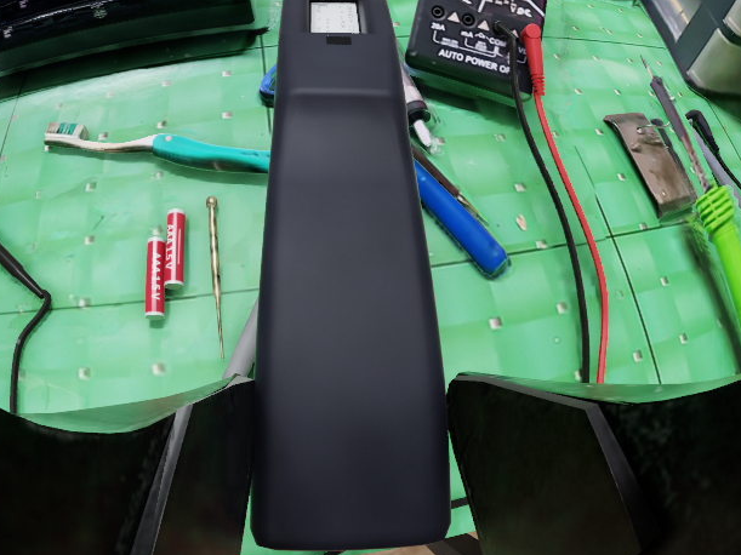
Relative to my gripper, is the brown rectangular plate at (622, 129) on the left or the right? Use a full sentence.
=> Measured against the claw, the brown rectangular plate at (622, 129) lies right.
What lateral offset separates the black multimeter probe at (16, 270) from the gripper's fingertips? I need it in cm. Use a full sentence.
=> Laterally, the black multimeter probe at (16, 270) lies away from the gripper tips by 17.8 centimeters left.
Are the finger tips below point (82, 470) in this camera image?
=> No.
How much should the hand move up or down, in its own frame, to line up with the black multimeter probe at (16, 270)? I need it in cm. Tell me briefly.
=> The gripper should go 4.8 centimeters down.
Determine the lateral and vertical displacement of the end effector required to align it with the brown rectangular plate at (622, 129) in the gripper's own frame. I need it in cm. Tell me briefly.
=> You'd move 21.1 centimeters right and 1.5 centimeters up.
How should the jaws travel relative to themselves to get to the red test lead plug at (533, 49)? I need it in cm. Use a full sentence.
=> Relative to the jaws and in their own frame, the red test lead plug at (533, 49) is 12.3 centimeters right, 6.1 centimeters up and 18.4 centimeters forward.
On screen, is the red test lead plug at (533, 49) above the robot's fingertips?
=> Yes.
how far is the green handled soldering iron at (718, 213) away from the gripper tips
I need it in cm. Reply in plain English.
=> Straight-line range from the fingertips to the green handled soldering iron at (718, 213): 25.1 centimeters.
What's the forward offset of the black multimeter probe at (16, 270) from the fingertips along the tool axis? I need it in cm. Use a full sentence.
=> The forward distance from the fingertips along the gripper's pointing direction to the black multimeter probe at (16, 270) is 10.9 centimeters.
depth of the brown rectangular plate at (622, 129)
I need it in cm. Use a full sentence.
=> Measured from the camera, the brown rectangular plate at (622, 129) is 26.0 centimeters away.
